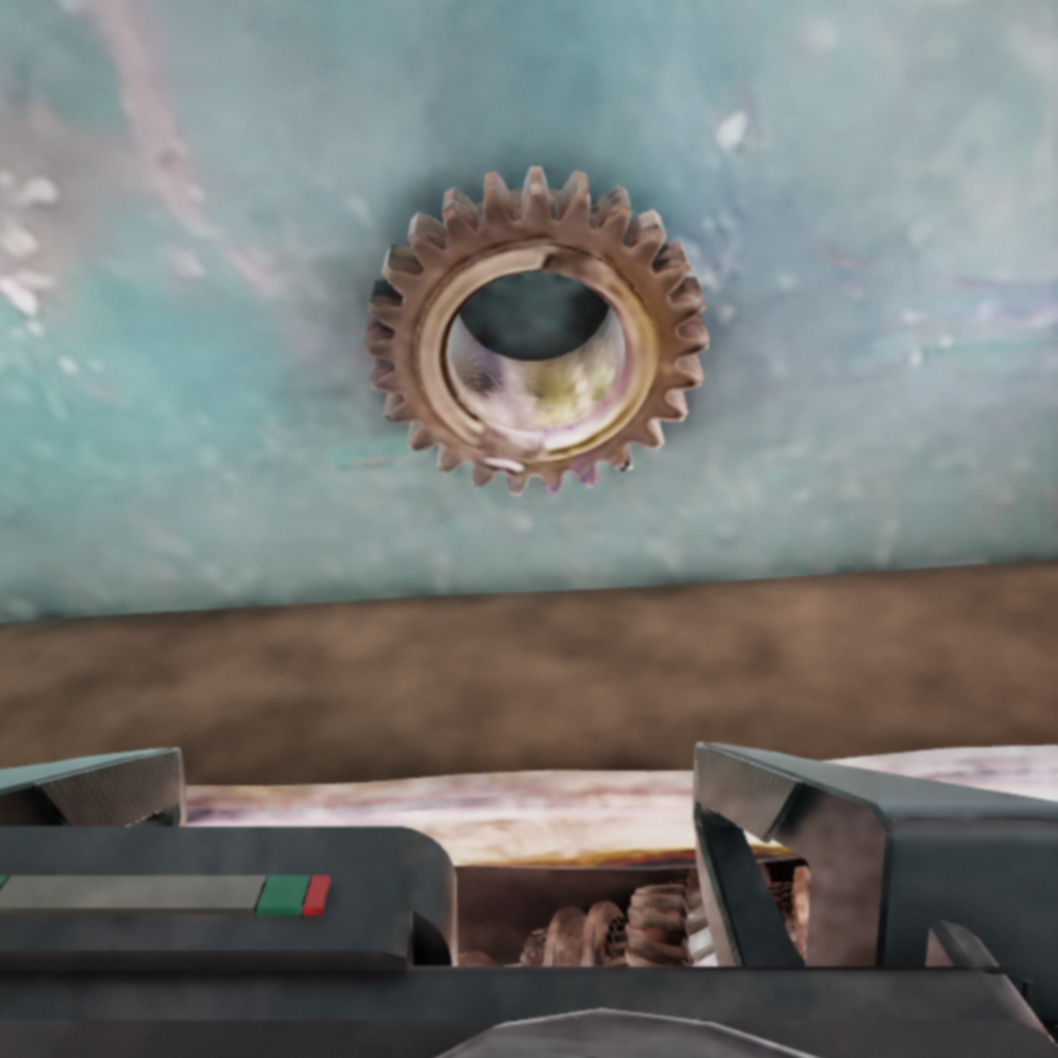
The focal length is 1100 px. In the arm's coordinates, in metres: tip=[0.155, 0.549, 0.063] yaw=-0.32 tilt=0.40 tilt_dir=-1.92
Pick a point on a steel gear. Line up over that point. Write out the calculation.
Steel gear: at (507, 230)
Spot straight below the gripper: (468, 402)
Offset right in the image ≈ 0.010 m
Offset up in the image ≈ 0.061 m
Image right, in the arm's axes = (cos(yaw), sin(yaw)) = (cos(-0.32), sin(-0.32)) = (0.949, -0.315)
Image up, in the arm's axes = (-sin(yaw), cos(yaw)) = (0.315, 0.949)
Move = offset right × image right + offset up × image up = 0.010 × (0.949, -0.315) + 0.061 × (0.315, 0.949) = (0.029, 0.055) m
New position = tip + move = (0.155, 0.549) + (0.029, 0.055) = (0.184, 0.604) m
Length of the move = √(0.029² + 0.055²) = 0.062 m
Lined up before the move (within 0.02 m)? 0.062 ≥ 0.02, so no
